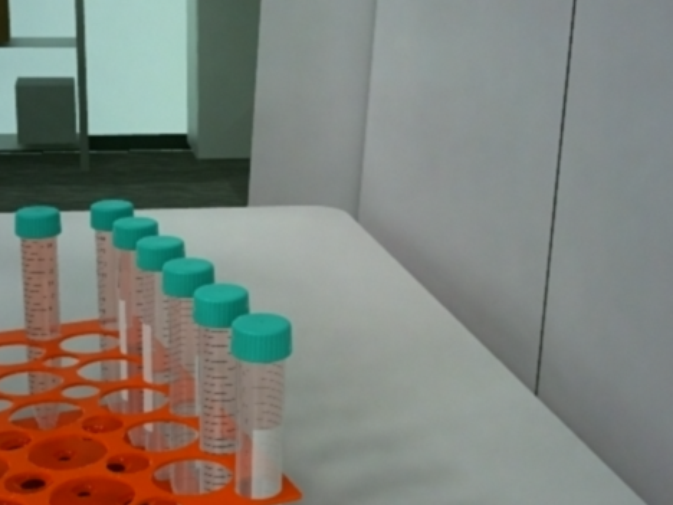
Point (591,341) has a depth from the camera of 597 millimetres.
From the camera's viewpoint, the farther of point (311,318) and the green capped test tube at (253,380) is point (311,318).
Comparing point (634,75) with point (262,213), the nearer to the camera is point (634,75).
